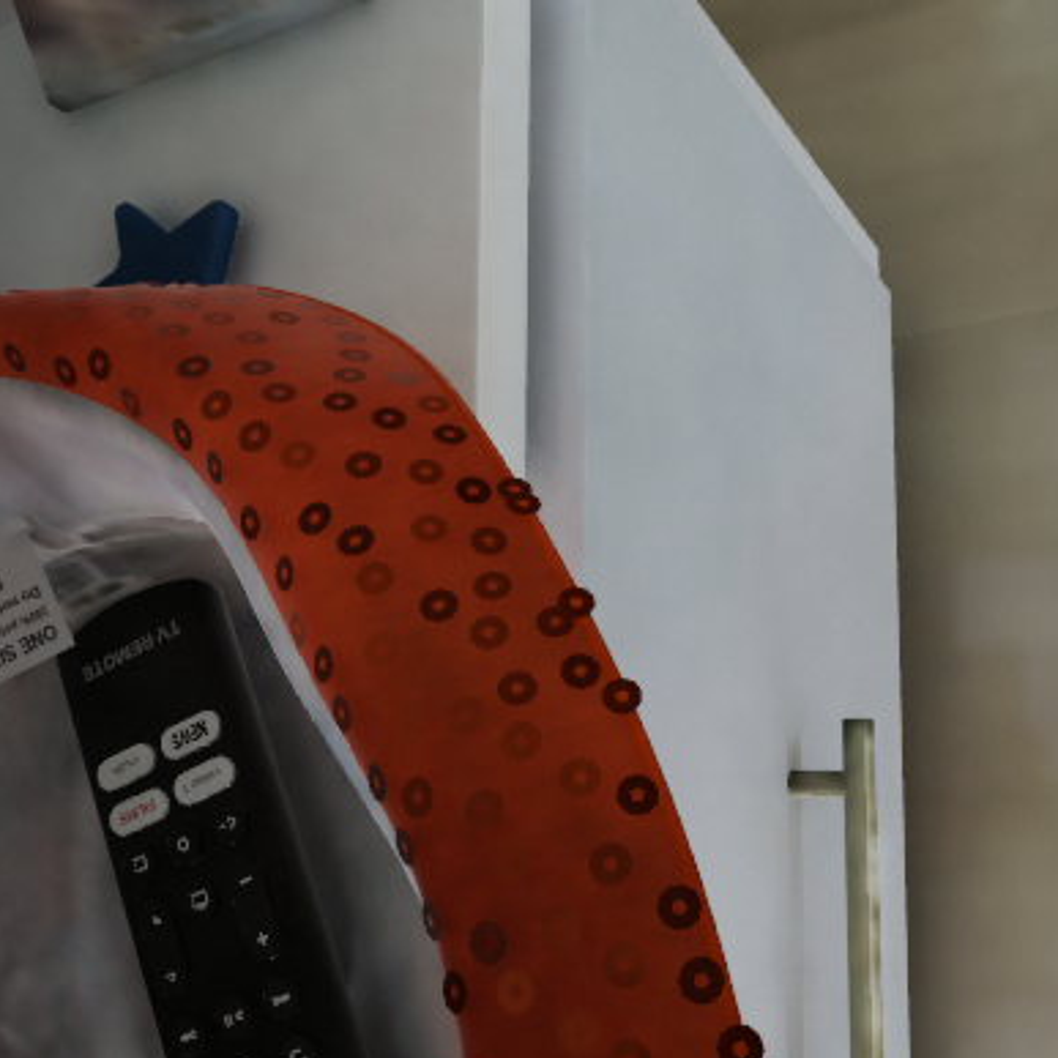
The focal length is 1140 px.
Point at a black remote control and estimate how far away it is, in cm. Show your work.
Pixel: (190, 742)
Opposite edges: (128, 930), (311, 872)
Span in the image = sqrt((311 - 128)^2 + (930 - 872)^2) = 192 px
Real span ≈ 3.8 cm
Depth = focal length * real span / span in the image = 1140 * 3.8 / 192 = 22.6 cm
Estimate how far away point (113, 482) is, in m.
0.185
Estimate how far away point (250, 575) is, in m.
0.152
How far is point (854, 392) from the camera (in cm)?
44.0
